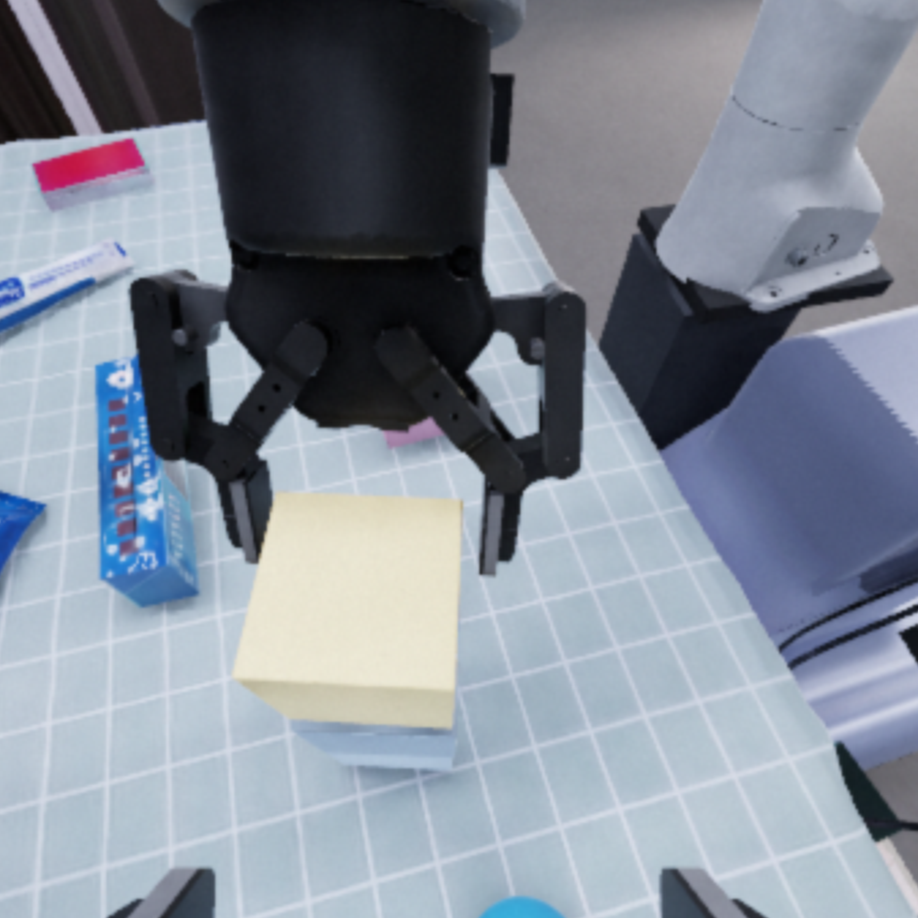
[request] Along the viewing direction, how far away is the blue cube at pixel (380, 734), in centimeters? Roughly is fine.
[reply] About 23 centimeters.
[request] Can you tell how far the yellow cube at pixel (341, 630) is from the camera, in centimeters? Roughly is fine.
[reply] About 18 centimeters.
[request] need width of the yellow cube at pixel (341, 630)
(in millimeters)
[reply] About 70 millimeters.
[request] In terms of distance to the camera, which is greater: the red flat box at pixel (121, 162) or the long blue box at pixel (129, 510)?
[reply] The red flat box.
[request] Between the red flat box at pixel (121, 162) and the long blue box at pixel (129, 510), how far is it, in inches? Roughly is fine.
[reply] About 21 inches.
